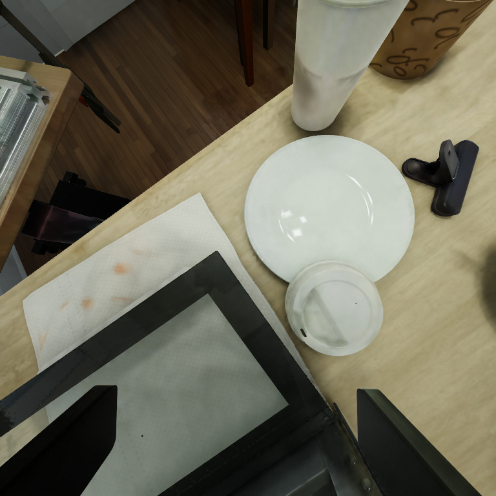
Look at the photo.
How far away is the black clip at 453,179 from the hand's fingertips? Use mm. Answer: Roughly 272 mm
Is the white plate at 356,192 located at the right of the gripper, in this picture? (Y/N) Answer: Y
Is the white lid to your left, gripper-wise? (Y/N) Answer: N
Current distance from fingertips to the point at 336,445? Use mm. Answer: Roughly 134 mm
How far apart sideways are the gripper tips and the point at 232,182, and in what direction? Use mm. Answer: 15 mm left
